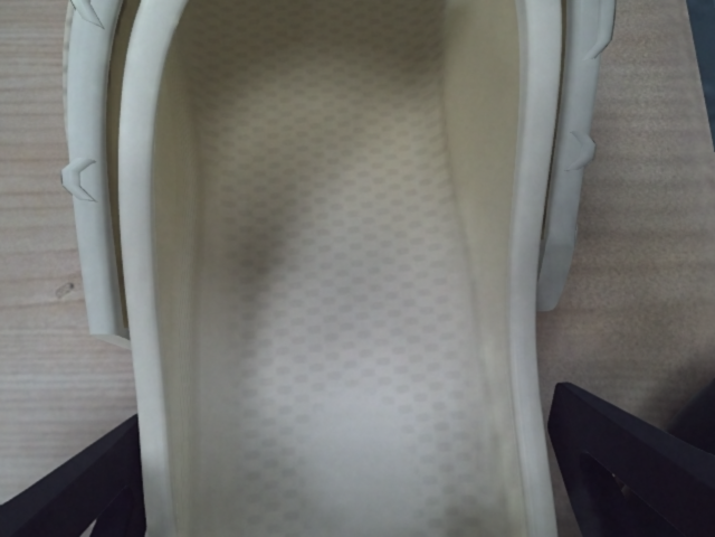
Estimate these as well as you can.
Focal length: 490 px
From where the camera stands, is point (511, 7) or point (277, 52) closer?
It looks like point (511, 7) is nearer.

Tell me the distance between point (277, 52) and point (183, 472).
Around 113 mm, point to point.

How distant is point (82, 194) from point (105, 328)?
I get 24 mm.

